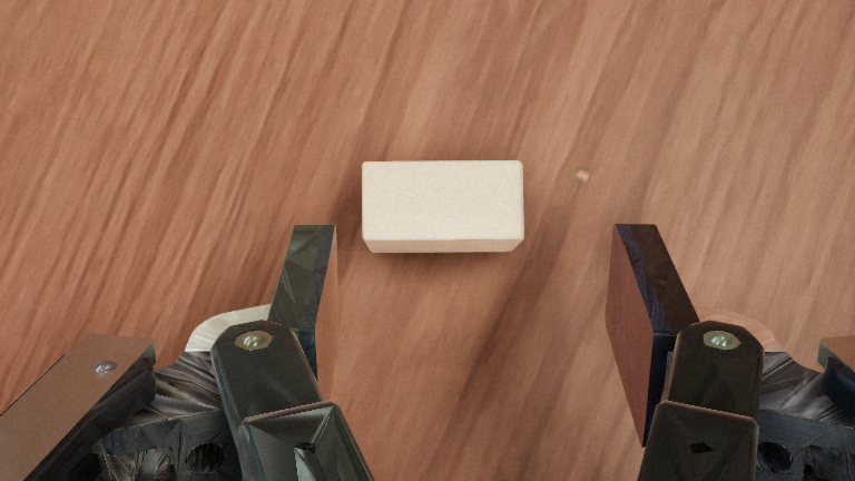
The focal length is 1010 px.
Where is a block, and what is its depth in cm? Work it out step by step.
Location: (438, 203)
Opposite edges: (362, 206), (522, 206)
Apparent size = 522 - 362 = 160 px
Real size ≈ 2.9 cm
Distance = focal length * real size / apparent size = 1010 * 2.9 / 160 = 18.3 cm
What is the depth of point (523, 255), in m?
0.213
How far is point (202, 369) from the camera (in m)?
0.142
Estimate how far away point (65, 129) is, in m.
0.215
